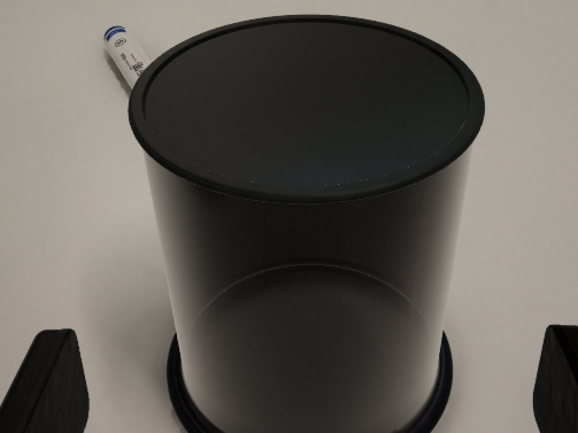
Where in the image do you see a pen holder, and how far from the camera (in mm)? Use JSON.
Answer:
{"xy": [331, 233], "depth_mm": 154}

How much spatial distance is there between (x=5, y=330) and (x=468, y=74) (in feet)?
0.578

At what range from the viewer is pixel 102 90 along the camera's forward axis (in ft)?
1.253

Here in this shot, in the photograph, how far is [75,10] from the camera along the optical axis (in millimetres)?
457

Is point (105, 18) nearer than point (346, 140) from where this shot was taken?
No

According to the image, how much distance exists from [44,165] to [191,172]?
0.657 feet

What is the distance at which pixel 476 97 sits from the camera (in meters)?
0.172

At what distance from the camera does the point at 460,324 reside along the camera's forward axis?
0.253 metres

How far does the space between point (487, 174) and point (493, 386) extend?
0.375ft

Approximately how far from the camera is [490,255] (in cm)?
27.9

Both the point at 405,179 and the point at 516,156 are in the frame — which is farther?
the point at 516,156

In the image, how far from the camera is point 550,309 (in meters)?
0.257

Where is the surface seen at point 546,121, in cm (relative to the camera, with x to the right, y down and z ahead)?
(12.2, -4.5, 35.0)

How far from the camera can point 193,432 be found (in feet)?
0.710

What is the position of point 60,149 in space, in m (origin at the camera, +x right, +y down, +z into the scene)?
(-0.103, -0.030, 0.341)

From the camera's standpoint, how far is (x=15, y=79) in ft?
1.287

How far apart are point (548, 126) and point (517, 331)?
0.437ft

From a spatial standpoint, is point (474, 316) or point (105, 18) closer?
point (474, 316)
